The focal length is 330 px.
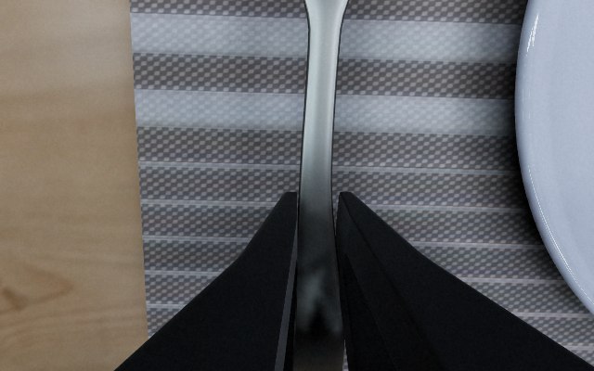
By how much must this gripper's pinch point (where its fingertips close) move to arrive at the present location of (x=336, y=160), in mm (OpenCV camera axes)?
(8, -15, 26)

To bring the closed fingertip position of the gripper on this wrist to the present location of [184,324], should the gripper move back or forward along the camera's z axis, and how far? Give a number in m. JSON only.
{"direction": "back", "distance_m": 0.050}

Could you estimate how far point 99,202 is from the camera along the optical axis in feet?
0.370

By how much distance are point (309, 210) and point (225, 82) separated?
5.4cm

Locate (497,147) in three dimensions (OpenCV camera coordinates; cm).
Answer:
(6.6, -1.2, 10.8)

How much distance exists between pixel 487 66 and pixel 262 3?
7.3 cm

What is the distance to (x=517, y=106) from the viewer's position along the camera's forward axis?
8.9 cm

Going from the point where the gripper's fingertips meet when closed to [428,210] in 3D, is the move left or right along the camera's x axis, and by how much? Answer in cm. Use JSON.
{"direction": "right", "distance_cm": 4.0}

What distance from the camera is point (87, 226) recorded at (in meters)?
0.114

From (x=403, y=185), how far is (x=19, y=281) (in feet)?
0.457

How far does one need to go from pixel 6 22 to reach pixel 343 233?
12.3 cm

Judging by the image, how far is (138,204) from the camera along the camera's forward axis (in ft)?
0.371

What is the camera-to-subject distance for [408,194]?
0.362 feet

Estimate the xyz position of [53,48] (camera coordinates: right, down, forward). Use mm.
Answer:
(-78, -44, 105)

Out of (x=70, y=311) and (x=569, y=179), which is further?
(x=70, y=311)

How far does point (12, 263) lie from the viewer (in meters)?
0.116

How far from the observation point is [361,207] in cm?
6.6

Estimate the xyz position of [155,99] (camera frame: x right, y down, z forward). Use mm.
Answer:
(-45, -27, 105)

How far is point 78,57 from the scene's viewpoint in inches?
4.14

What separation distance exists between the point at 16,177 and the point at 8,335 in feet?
0.196

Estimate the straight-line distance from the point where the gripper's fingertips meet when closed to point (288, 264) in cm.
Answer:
3.9

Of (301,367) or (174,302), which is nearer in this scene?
(301,367)

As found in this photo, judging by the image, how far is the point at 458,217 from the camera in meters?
0.112

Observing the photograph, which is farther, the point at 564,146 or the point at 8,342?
the point at 8,342
